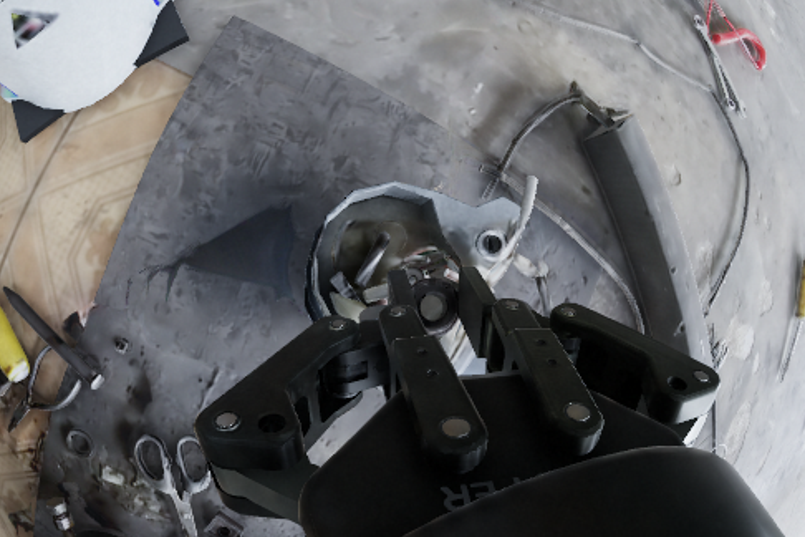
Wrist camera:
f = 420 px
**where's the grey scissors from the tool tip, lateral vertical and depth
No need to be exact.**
18 centimeters left, 22 centimeters down and 4 centimeters forward

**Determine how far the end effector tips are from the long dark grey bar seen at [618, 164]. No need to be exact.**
25 centimeters

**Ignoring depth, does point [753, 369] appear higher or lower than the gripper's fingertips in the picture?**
lower

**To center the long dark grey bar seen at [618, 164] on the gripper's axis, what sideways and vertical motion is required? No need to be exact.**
19 centimeters right and 5 centimeters up

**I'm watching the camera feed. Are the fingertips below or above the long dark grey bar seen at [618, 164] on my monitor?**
below

